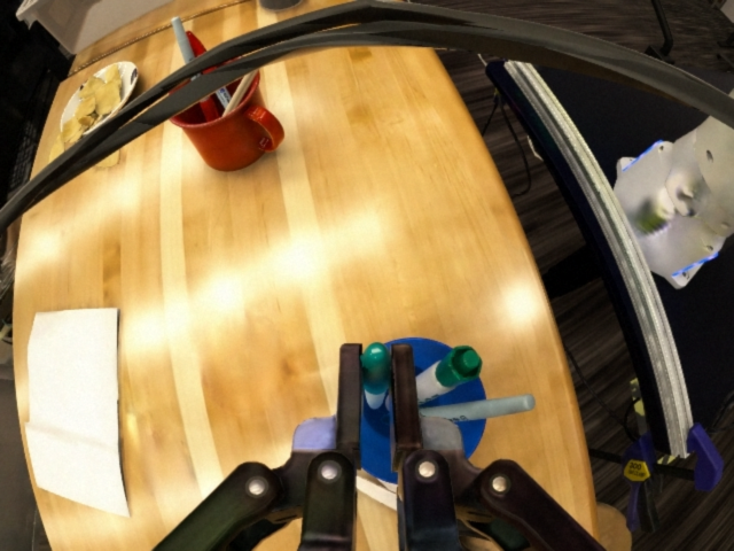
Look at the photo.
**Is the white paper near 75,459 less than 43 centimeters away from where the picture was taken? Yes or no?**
Yes

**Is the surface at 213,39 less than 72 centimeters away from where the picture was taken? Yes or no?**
Yes

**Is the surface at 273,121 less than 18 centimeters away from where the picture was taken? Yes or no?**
No

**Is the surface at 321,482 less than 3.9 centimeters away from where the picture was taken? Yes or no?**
No

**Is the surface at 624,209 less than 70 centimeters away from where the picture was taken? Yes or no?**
Yes

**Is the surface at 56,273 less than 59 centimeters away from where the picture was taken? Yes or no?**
Yes

